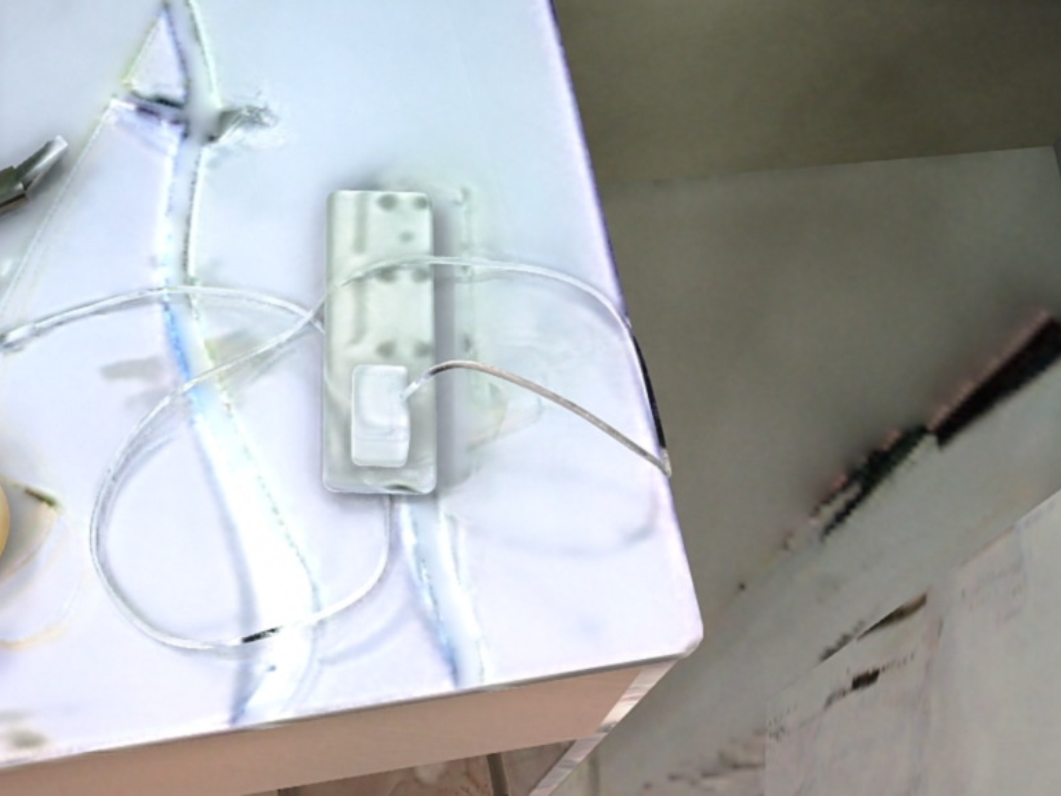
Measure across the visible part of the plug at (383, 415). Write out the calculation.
True size ≈ 2.5 cm
Edge pixels: (352, 415), (410, 415)
Size in the image = 410 - 352 = 58 px
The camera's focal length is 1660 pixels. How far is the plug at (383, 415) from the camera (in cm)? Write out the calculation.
Distance = focal length * true size / size in the image = 1660 * 2.5 / 58 = 71.6 cm
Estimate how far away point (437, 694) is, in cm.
73.3
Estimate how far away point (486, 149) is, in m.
0.825
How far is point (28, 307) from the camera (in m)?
0.790
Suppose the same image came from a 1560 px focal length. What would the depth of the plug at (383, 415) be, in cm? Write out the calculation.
Distance = focal length * true size / size in the image = 1560 * 2.5 / 58 = 67.2 cm
